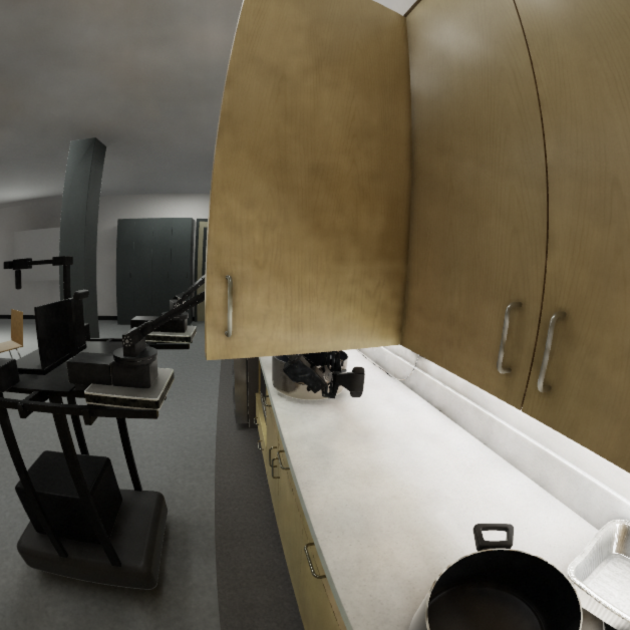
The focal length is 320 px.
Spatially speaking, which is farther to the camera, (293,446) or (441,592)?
(293,446)

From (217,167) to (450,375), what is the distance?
0.981 meters

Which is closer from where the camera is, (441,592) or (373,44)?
(441,592)

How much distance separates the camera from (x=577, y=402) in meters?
0.282

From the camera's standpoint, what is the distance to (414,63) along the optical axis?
588mm

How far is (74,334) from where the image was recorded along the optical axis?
903mm

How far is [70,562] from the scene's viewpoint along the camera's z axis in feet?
2.389

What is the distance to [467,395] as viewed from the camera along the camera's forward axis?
3.110 feet

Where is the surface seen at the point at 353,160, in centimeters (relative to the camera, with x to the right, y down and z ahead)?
(7.9, -31.9, 59.4)

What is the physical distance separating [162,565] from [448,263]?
1.674 m

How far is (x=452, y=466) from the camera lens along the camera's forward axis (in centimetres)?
73.5

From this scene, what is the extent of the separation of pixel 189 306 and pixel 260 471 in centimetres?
160.1

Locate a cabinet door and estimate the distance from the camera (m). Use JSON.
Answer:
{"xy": [342, 98], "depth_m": 0.556}

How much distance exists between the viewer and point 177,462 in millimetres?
1876

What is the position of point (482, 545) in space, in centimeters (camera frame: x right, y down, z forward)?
(27.2, 37.5, 36.9)

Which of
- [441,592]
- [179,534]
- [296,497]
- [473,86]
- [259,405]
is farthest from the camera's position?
[259,405]

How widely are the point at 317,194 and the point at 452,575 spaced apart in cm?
71.5

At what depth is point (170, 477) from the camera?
171.5 centimetres
